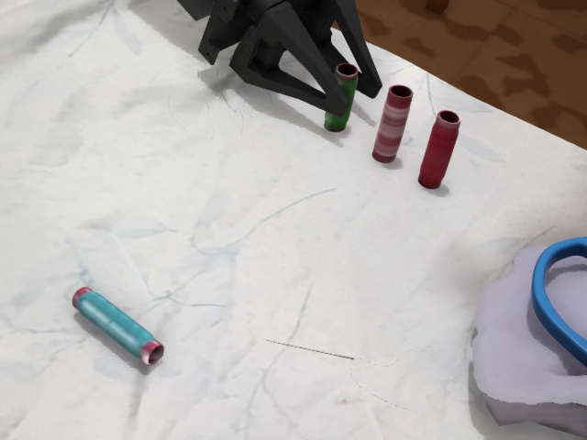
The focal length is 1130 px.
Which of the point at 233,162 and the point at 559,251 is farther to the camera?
the point at 233,162

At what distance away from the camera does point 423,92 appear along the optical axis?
80.5 centimetres

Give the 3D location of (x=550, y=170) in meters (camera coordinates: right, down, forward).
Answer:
(0.174, -0.033, 0.765)

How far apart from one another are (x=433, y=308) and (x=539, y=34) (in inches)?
64.04

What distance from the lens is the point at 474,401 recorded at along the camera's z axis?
2.043ft

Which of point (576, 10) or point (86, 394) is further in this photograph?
point (576, 10)

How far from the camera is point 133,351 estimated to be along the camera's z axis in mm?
600

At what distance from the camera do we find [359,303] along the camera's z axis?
0.660 meters

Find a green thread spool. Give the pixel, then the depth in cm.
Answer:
(342,75), 72.4 cm

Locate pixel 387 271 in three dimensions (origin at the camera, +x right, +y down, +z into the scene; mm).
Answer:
(57, 31, 680)

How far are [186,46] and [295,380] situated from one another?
0.957ft

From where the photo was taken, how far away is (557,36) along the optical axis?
86.32 inches

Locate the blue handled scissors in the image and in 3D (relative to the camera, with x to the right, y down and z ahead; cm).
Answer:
(537, 288), at (13.3, 3.7, 61.5)

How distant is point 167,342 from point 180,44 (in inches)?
10.42

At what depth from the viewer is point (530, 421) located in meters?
0.603

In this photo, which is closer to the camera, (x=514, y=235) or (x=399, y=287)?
(x=399, y=287)

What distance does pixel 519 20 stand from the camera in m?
2.211

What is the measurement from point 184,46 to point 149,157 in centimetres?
11.8

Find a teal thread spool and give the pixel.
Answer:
(139, 348)

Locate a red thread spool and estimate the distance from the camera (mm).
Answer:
(428,179), 728 mm

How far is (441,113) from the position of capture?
2.300 feet
